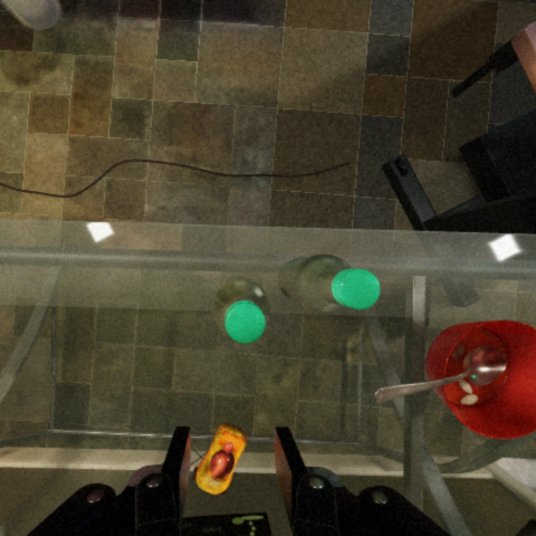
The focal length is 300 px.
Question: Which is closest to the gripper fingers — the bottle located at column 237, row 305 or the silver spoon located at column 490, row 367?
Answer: Closest is the bottle.

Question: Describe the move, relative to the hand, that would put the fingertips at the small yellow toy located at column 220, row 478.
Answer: Estimate: 0.9cm left, 14.1cm down and 17.4cm forward.

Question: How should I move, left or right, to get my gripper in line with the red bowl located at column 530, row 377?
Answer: Should be right.

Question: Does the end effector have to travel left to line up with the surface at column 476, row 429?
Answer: No

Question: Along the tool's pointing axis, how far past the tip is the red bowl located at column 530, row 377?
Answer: The red bowl located at column 530, row 377: 17.1cm.

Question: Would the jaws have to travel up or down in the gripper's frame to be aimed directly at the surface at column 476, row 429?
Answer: In the gripper's own frame, the vertical direction toward the surface at column 476, row 429 is down.

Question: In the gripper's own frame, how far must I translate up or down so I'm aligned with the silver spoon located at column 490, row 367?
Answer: For the arm to point straight at the silver spoon located at column 490, row 367, its up/down shift in gripper coordinates is 2.7cm down.

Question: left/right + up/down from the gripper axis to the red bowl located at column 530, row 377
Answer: It's 32.5cm right and 3.1cm down in the gripper's frame.

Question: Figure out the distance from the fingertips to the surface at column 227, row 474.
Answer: Around 21.9cm, I'd say.

